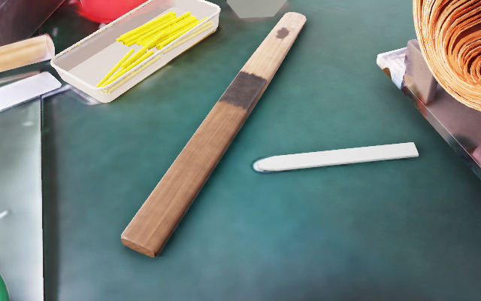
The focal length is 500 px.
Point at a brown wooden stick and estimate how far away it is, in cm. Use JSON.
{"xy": [173, 201], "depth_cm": 33.1}
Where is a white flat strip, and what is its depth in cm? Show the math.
Location: (297, 162)
Edges: (258, 165), (417, 149)
Span in the image = √((417 − 258)² + (165 − 149)²) = 160 px
Real span ≈ 11.3 cm
Depth = focal length × real span / span in the image = 500 × 11.3 / 160 = 35.3 cm
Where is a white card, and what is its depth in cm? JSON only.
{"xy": [31, 90], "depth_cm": 43.4}
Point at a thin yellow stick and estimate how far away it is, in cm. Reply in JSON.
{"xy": [138, 52], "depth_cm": 45.4}
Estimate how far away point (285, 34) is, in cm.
46.0
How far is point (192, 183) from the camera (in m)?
0.341
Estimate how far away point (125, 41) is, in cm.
47.4
